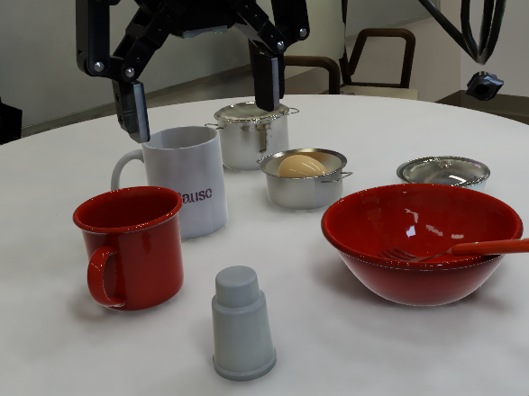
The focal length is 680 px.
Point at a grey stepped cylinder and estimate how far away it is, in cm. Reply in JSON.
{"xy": [244, 346], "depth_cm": 46.3}
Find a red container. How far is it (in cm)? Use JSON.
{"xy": [129, 251], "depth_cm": 54.3}
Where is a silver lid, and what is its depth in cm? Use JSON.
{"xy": [449, 171], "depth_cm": 72.2}
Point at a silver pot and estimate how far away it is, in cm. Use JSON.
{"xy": [293, 195], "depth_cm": 73.2}
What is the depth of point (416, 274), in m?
0.50
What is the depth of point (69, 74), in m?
1.88
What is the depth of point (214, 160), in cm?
68.4
